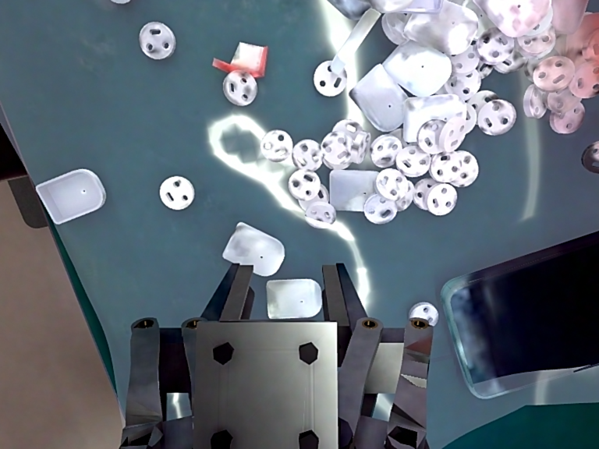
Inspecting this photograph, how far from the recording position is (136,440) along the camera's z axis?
97 millimetres

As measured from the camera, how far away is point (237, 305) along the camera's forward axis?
171mm

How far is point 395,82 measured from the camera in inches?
8.00

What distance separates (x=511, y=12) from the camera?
18.2cm

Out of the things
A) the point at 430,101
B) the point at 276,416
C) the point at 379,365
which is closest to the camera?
the point at 276,416

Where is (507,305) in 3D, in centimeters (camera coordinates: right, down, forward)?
(12.3, 4.8, 23.2)

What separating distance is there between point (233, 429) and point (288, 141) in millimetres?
164

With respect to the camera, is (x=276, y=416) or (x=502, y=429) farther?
(x=502, y=429)

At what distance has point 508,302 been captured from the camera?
0.759ft

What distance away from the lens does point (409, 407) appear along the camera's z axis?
4.23 inches

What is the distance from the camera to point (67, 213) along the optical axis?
21.4 centimetres

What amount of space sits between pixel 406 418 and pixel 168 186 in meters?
0.16

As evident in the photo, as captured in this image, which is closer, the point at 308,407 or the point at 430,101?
the point at 308,407

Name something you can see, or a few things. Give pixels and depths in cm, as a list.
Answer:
- black phone (492, 327): 23.5 cm
- white holed disc (144, 37): 20.0 cm
- white plastic cover (346, 193): 21.6 cm

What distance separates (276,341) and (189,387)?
9.0 cm

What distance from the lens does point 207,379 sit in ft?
0.24

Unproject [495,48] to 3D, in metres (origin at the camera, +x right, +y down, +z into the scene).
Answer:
(0.097, -0.087, 0.195)

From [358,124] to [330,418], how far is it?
0.17 meters
